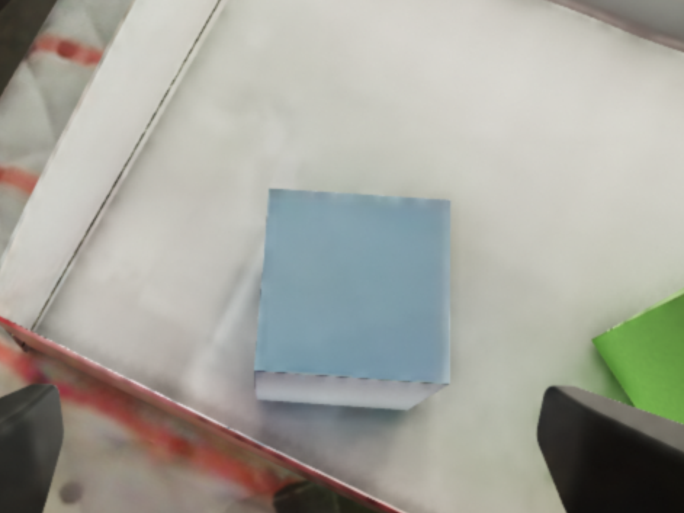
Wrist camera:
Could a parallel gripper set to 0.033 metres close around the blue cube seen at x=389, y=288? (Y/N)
N
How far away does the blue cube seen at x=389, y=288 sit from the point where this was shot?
0.203 metres
